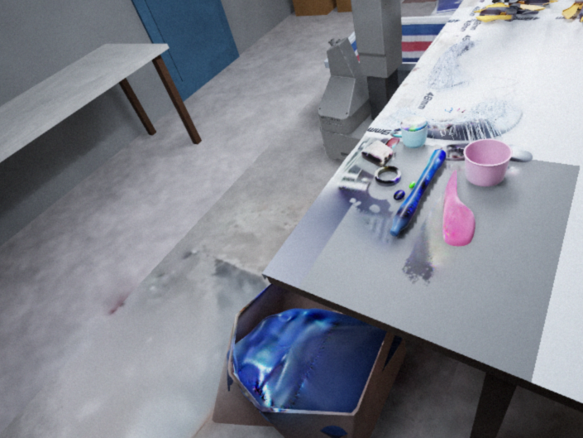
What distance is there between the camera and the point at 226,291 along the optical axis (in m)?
1.900

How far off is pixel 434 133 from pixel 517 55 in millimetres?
545

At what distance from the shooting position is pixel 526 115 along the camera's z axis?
1136 mm

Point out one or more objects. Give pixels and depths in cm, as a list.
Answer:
- pink tub (482, 153): 101.2 cm
- light blue mug (409, 138): 112.4 cm

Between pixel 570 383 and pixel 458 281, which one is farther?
pixel 458 281

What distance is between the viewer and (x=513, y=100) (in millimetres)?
1199

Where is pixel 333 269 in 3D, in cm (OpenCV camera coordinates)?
(10.0, 11.9, 91.9)

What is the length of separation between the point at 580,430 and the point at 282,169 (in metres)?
1.862

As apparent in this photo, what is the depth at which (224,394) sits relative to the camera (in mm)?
1428

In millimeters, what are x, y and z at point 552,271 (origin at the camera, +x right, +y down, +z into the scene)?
(528, 105, 785)

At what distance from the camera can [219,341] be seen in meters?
1.713

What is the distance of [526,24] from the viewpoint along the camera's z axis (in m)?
1.512

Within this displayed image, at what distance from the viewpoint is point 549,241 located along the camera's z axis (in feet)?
2.733

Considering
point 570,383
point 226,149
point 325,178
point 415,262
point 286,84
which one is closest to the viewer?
point 570,383

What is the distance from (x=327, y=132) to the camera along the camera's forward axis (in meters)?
2.219

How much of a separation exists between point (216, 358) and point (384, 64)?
1.573 m

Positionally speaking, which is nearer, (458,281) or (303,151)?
(458,281)

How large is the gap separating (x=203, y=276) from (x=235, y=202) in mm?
544
